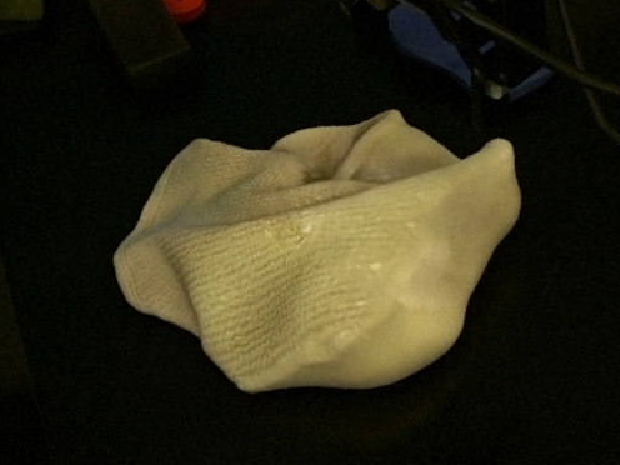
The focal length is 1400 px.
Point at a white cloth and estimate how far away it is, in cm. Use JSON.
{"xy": [266, 251], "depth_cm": 79.3}
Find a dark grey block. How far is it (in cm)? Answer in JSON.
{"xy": [130, 39], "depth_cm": 101.0}
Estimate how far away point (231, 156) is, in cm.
89.4
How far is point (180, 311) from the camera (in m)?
0.833
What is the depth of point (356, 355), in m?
0.763
